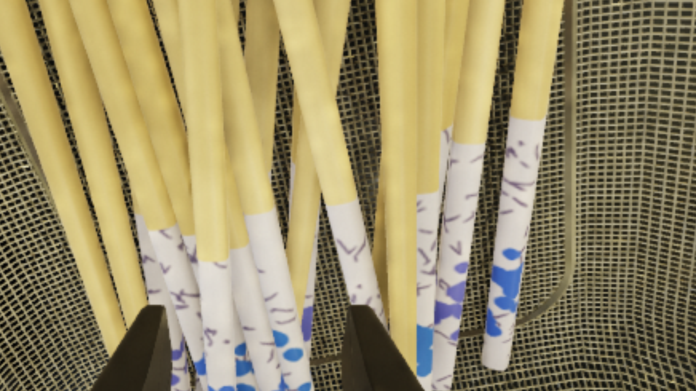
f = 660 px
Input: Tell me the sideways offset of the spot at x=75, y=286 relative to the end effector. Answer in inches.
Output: left by 1.8
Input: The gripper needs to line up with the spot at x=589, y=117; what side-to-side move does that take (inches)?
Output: right by 2.9
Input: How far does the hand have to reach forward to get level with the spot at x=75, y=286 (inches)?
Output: 1.9
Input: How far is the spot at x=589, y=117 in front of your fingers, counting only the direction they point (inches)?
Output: 2.4
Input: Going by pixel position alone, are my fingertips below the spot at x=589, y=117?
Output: yes
